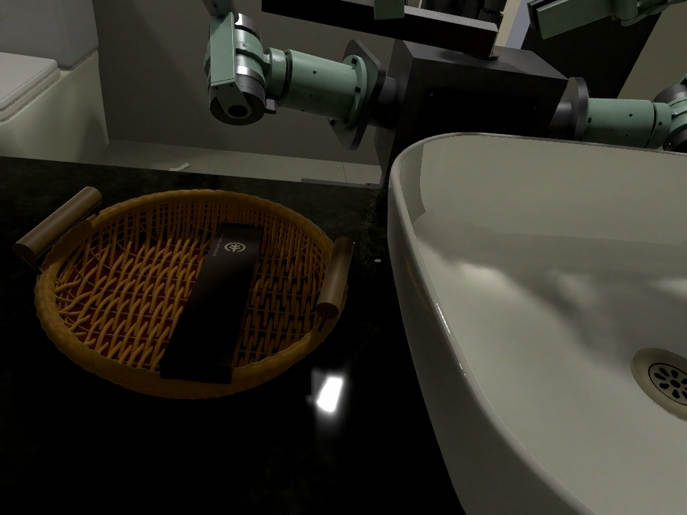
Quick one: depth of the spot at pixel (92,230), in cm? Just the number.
35.5
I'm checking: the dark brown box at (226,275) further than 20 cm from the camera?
yes
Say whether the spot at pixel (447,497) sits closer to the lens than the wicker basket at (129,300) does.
yes
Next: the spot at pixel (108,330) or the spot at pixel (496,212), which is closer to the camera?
spot at pixel (108,330)
